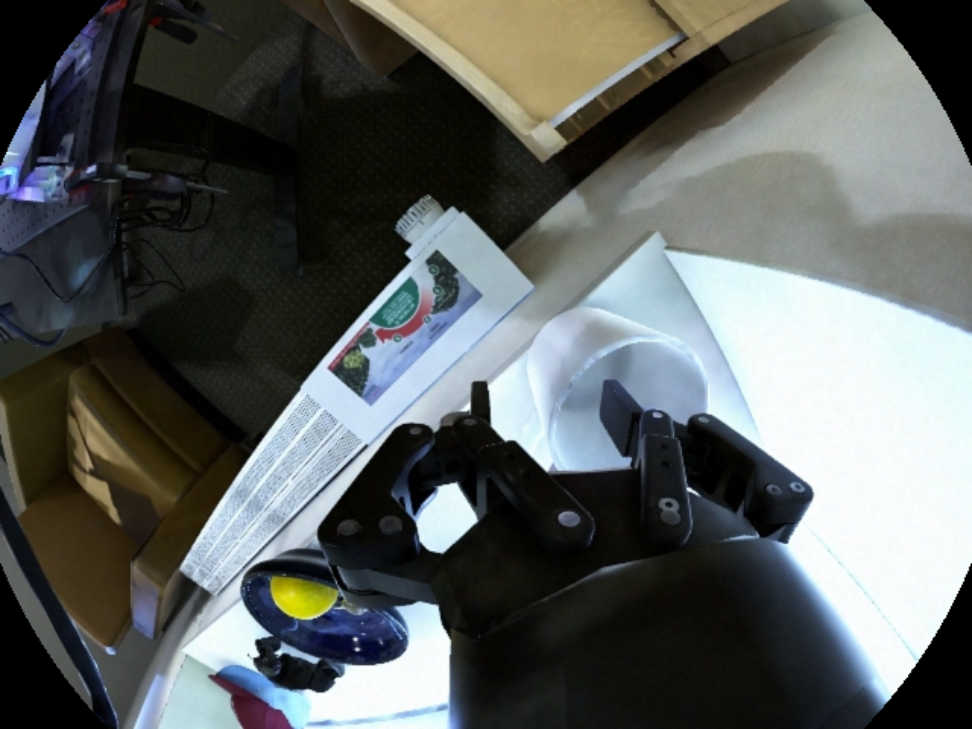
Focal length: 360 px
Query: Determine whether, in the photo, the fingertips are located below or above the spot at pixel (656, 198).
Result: below
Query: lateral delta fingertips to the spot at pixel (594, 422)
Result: right by 4.9 centimetres
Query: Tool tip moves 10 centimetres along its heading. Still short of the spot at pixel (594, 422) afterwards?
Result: no
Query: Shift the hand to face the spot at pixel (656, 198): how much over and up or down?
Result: right by 15.5 centimetres, then up by 12.6 centimetres
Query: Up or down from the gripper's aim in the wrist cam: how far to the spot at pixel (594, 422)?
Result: down by 5.0 centimetres
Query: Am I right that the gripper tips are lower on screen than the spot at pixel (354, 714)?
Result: no
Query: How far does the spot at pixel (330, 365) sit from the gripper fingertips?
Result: about 33.4 centimetres
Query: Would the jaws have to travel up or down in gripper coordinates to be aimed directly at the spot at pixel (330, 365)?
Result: down
